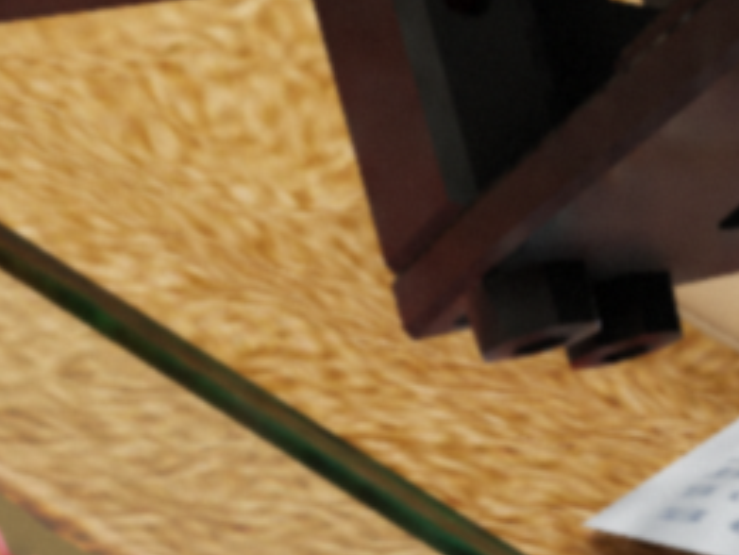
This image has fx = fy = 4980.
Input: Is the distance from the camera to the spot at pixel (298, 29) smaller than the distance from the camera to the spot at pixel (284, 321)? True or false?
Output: false
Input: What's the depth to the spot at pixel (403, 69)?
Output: Depth: 211 mm.
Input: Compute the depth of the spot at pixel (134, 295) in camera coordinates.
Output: 859 mm.
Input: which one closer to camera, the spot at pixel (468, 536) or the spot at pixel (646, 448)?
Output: The spot at pixel (468, 536) is closer to the camera.
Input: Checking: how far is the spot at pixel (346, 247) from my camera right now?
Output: Looks like 950 mm.
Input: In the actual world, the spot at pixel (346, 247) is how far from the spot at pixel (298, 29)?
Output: Looks like 74 mm.
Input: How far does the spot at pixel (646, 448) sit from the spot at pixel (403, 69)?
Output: 621 mm
